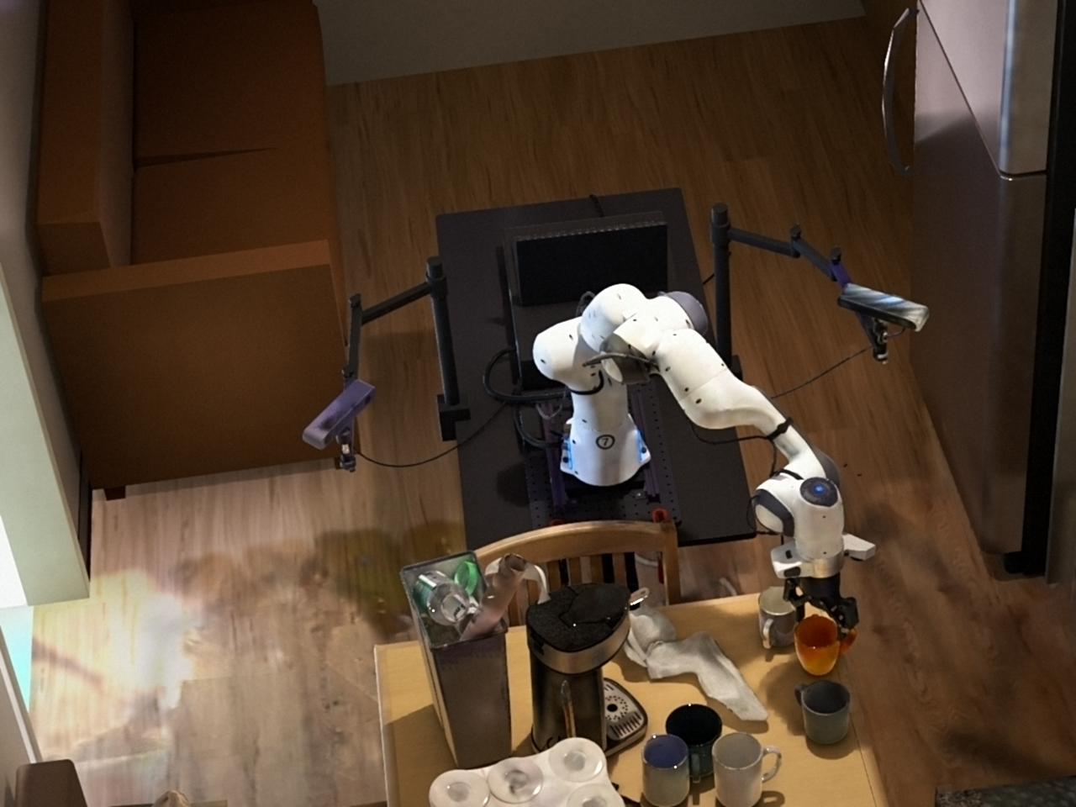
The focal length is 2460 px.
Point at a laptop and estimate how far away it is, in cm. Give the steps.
Pixel: (638, 260)
Edges: (516, 272), (667, 255)
Size in the image = √((667 - 516)² + (272 - 255)²) = 152 px
Real size ≈ 33.2 cm
Depth = focal length · real size / size in the image = 2460 · 33.2 / 152 = 537.3 cm
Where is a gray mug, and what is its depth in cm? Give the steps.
Pixel: (828, 718)
Edges: (819, 680), (830, 742)
Size in the image = √((830 - 819)² + (742 - 680)²) = 63 px
Real size ≈ 11.8 cm
Depth = focal length · real size / size in the image = 2460 · 11.8 / 63 = 460.8 cm
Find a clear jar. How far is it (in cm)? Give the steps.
Pixel: (435, 592)
Edges: (428, 616), (452, 580)
Size in the image = √((452 - 428)² + (616 - 580)²) = 43 px
Real size ≈ 7.8 cm
Depth = focal length · real size / size in the image = 2460 · 7.8 / 43 = 446.2 cm
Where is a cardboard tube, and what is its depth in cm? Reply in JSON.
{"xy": [487, 612], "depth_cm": 437.6}
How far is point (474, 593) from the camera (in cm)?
462.2
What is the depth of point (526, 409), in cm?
530.2
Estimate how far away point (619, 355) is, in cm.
451.6
